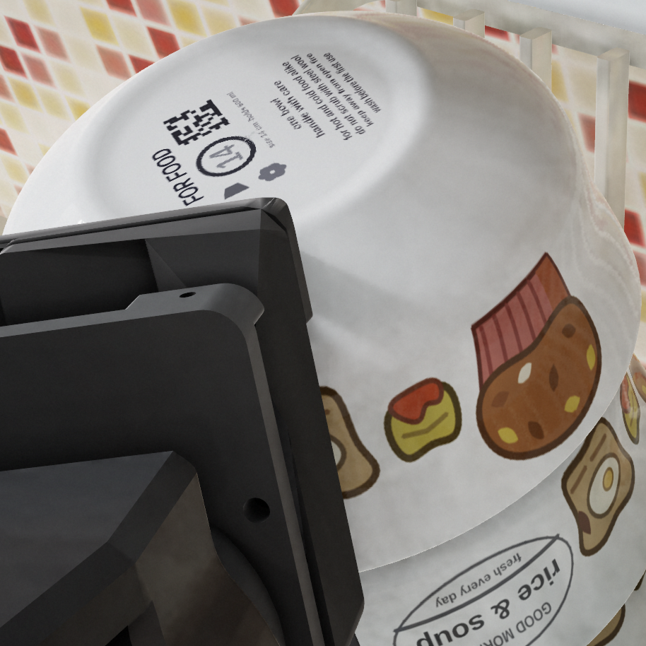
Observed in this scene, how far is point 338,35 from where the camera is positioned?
43.1 cm

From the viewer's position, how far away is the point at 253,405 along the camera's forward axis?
0.940 ft

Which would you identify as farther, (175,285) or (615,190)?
(615,190)

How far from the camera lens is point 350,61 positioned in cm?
42.4

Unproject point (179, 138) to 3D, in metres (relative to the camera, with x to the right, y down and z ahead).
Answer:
(-0.030, -0.038, 0.419)

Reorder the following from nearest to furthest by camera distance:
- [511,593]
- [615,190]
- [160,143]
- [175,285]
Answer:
1. [175,285]
2. [160,143]
3. [511,593]
4. [615,190]

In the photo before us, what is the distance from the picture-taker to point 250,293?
29.4cm

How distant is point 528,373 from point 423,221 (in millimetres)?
38

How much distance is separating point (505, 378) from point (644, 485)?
95mm

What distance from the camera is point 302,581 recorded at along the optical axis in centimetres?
29.5

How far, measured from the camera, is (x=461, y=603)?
44.2cm

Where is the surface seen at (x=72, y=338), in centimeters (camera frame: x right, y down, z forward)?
(-3.6, 0.2, 28.9)

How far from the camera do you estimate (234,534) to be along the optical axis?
0.294 meters

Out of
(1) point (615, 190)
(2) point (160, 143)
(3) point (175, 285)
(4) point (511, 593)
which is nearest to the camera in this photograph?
(3) point (175, 285)

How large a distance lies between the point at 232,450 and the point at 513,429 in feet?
0.390

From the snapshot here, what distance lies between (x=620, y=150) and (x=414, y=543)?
170 mm

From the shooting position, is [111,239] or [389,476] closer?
[111,239]

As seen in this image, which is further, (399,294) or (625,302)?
(625,302)

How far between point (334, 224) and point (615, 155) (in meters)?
0.164

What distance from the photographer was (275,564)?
294 millimetres

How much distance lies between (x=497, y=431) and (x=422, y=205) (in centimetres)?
4.7

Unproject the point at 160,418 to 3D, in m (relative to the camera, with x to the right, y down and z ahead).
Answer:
(-0.023, 0.014, 0.290)

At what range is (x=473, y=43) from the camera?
0.431 meters
